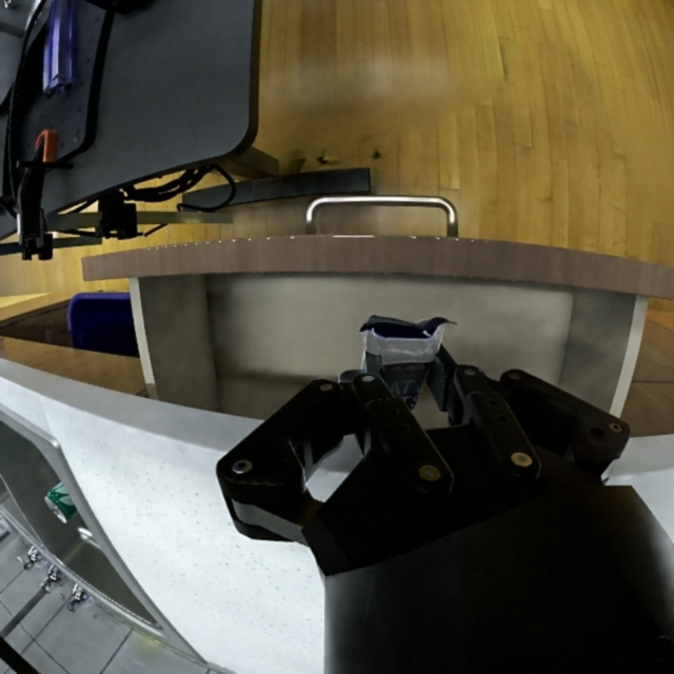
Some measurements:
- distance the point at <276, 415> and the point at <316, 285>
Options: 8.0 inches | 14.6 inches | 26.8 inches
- 8.0 inches
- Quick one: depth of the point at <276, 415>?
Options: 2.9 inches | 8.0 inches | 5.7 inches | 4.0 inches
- 4.0 inches
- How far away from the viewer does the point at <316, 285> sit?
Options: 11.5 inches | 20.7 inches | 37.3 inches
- 11.5 inches
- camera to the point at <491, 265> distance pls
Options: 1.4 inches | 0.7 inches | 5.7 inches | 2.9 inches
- 5.7 inches
